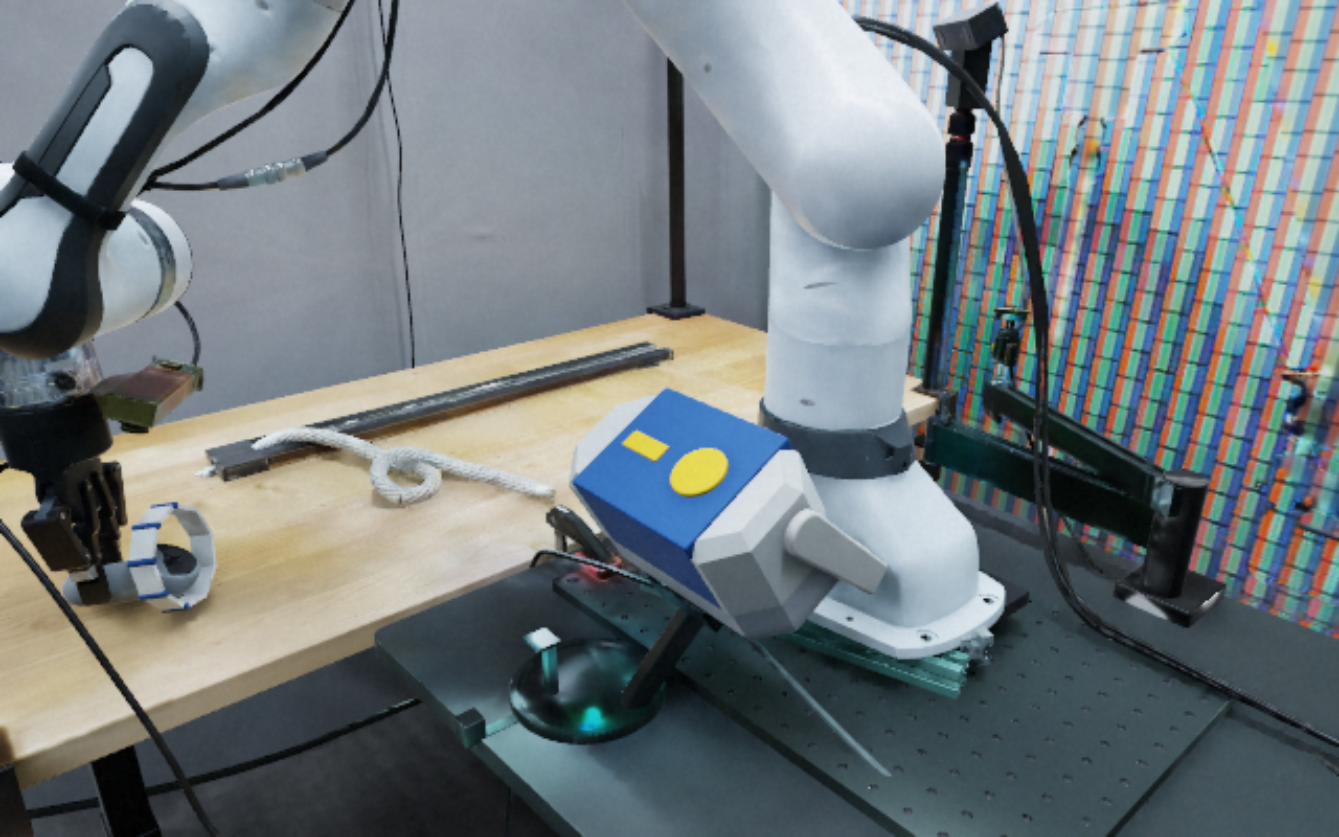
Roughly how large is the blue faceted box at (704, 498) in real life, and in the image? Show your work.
True size ≈ 19.0 cm
Endpoints: (630, 401), (801, 623)
Apparent size = √((801 − 630)² + (623 − 401)²) = 280 px
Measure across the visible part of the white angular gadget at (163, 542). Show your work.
True size ≈ 8.6 cm
Endpoints: (154, 606), (169, 502)
Apparent size = √((169 − 154)² + (606 − 502)²) = 105 px
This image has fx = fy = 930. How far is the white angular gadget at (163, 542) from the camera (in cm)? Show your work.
Distance = focal length × true size ÷ apparent size = 930 × 8.6 ÷ 105 = 76.2 cm
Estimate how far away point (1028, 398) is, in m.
0.955
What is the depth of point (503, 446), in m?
1.148
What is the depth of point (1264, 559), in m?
1.317
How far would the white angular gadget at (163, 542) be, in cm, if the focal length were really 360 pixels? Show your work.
Distance = focal length × true size ÷ apparent size = 360 × 8.6 ÷ 105 = 29.5 cm
